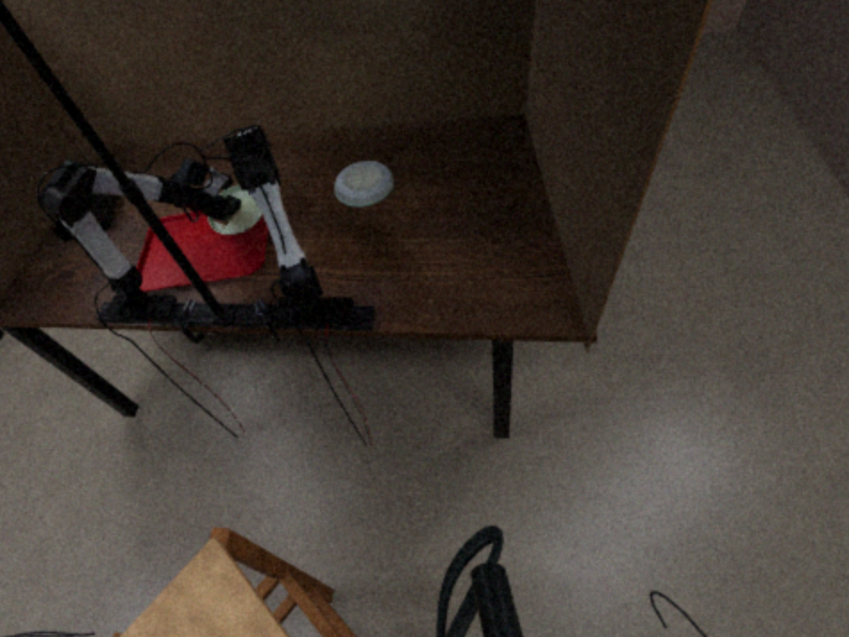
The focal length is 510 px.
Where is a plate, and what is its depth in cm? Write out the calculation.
Location: (358, 188)
Edges: (336, 182), (392, 182)
Size in pixels = 392 - 336 = 56 px
True size ≈ 17.4 cm
Depth = focal length · true size / size in pixels = 510 · 17.4 / 56 = 158.5 cm
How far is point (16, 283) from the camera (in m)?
1.638
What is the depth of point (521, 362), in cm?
188.4
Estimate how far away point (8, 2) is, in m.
1.621
